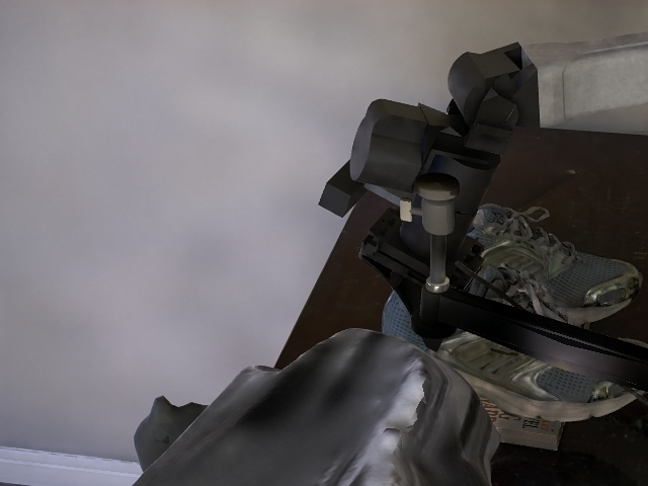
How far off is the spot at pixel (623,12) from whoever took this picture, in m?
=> The spot at pixel (623,12) has a depth from the camera of 2.04 m.
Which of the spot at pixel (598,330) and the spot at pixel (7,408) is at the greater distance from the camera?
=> For the spot at pixel (598,330) versus the spot at pixel (7,408), the deeper object is the spot at pixel (7,408).
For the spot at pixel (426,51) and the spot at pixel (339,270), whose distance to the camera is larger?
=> Comparing the spot at pixel (339,270) and the spot at pixel (426,51), the more distant object is the spot at pixel (426,51).
